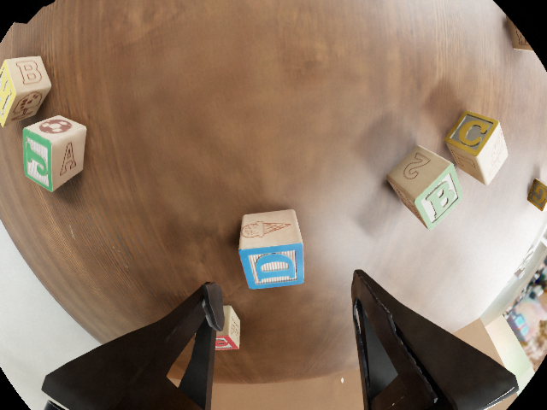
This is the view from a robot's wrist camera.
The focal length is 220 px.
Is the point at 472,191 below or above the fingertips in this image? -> The point at 472,191 appears above the fingertips in the image.
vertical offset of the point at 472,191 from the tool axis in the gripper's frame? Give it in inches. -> It's 1.3 in up in the gripper's frame.
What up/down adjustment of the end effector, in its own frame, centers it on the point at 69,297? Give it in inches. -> Shift 4.0 in down.
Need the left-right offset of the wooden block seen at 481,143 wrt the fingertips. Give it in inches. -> I'd say 4.3 in right.
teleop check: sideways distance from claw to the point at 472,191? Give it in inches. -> Should be 6.2 in right.
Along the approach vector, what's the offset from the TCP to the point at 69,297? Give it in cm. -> Still 4.1 cm.
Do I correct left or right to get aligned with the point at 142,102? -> left
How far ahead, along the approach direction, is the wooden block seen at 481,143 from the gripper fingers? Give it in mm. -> Approx. 14 mm.
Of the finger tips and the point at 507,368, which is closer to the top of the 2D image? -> The finger tips are closer to the top edge than the point at 507,368.
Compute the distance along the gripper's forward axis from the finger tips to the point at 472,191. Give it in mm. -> About 49 mm.
